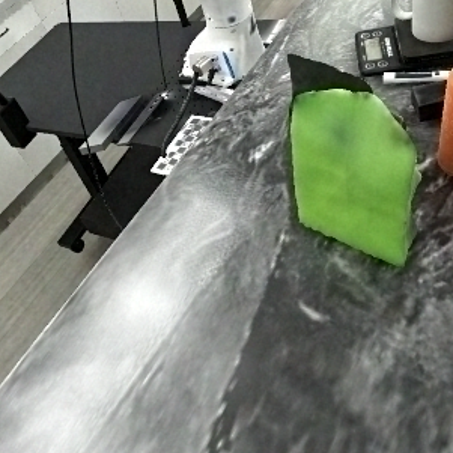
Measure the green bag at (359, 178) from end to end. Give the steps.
Actual size: about 14.9 cm
Opposite edges: (293, 178), (421, 178)
Size in pixels = 421 - 293 = 128 px
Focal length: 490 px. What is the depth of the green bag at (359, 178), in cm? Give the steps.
Distance = focal length * actual size / size in pixels = 490 * 14.9 / 128 = 57.0 cm
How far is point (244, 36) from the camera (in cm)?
113.7
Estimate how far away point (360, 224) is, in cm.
58.4
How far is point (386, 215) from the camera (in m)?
0.545
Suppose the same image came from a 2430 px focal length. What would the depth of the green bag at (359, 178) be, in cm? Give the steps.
Distance = focal length * actual size / size in pixels = 2430 * 14.9 / 128 = 282.9 cm
